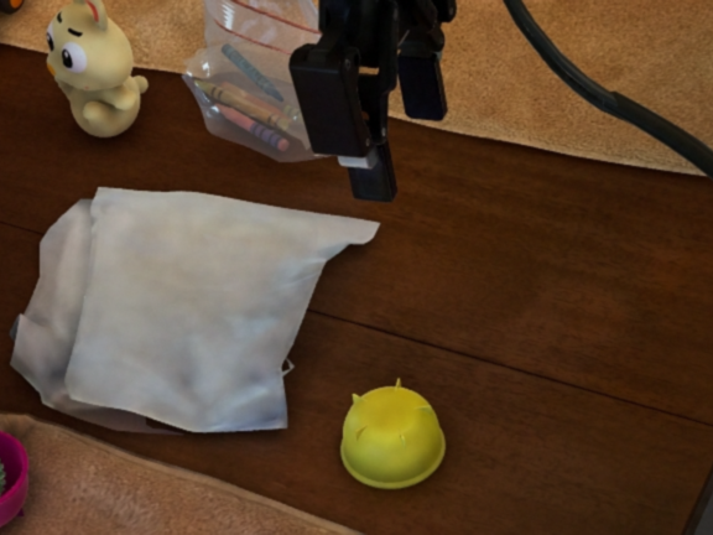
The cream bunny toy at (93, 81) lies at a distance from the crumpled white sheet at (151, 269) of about 0.5 ft.
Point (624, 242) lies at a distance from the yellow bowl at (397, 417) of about 0.7 ft.
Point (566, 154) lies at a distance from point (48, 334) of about 1.2 ft.
